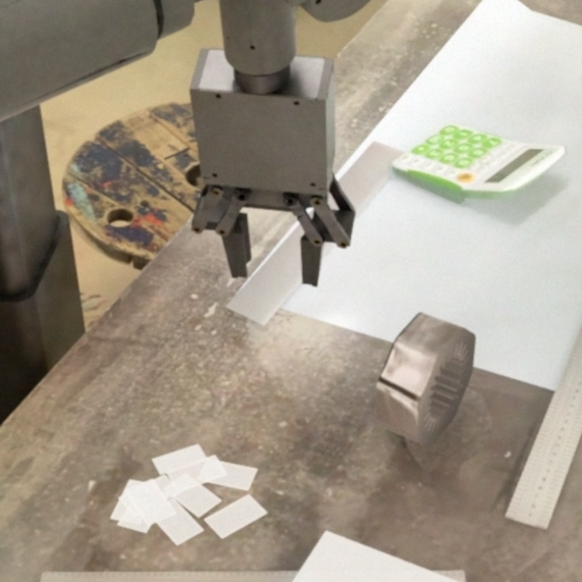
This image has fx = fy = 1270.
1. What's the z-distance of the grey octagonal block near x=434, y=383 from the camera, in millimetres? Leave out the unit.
980
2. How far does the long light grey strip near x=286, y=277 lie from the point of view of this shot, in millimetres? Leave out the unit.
1199
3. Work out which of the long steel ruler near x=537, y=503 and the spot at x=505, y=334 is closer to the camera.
long steel ruler near x=537, y=503
